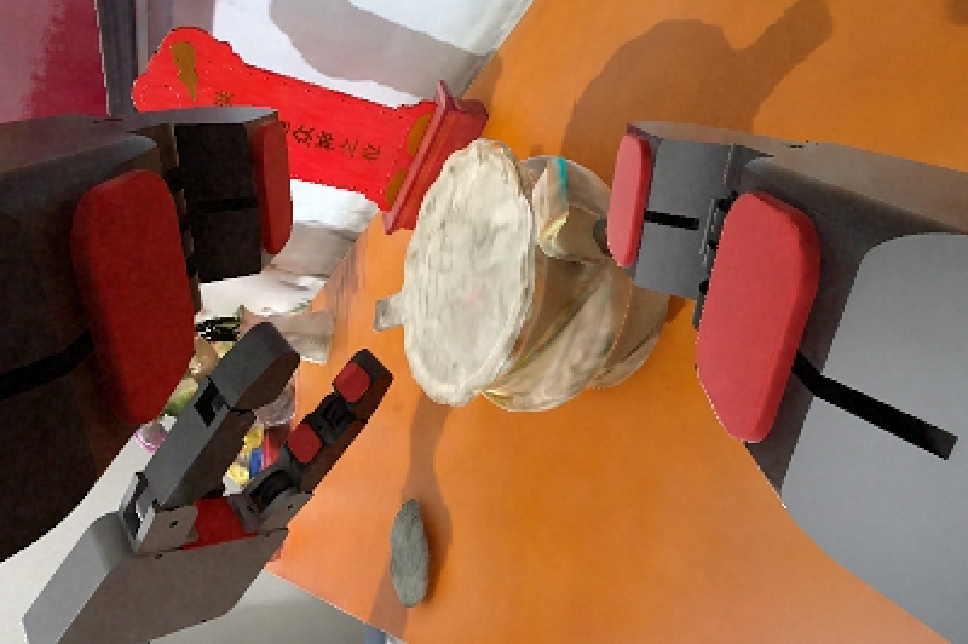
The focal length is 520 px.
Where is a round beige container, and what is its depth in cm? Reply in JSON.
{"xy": [531, 240], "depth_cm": 24.9}
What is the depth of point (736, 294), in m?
0.079
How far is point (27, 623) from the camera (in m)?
0.388
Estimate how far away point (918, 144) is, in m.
0.211
